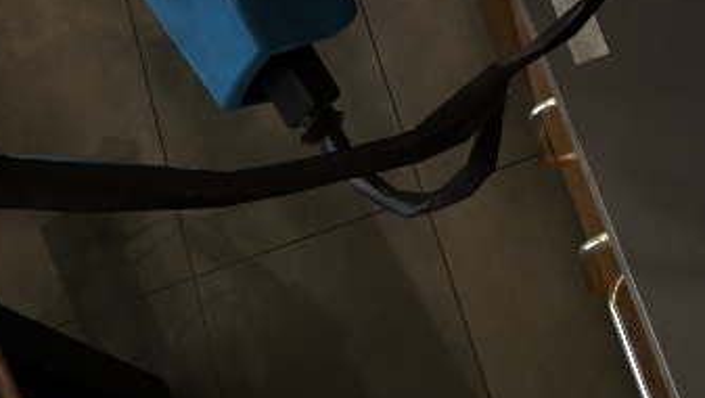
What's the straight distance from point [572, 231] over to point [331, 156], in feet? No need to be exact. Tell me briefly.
Straight-line distance, point [572, 231] to point [331, 156]: 4 ft.
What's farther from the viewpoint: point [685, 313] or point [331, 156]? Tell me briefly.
From the camera's viewpoint, the farther of point [685, 313] and point [331, 156] is point [685, 313].
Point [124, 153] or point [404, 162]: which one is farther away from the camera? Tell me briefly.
For point [124, 153] versus point [404, 162], the deeper object is point [124, 153].
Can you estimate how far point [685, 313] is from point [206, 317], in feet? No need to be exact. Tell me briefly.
The distance from point [206, 317] to point [685, 313] is 3 ft.
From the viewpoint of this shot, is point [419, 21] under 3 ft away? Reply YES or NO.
NO
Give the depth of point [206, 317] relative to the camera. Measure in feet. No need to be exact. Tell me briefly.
Measured from the camera, point [206, 317] is 5 ft away.
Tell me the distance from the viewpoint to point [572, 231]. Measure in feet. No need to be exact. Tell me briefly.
Looking through the camera, point [572, 231] is about 5 ft away.
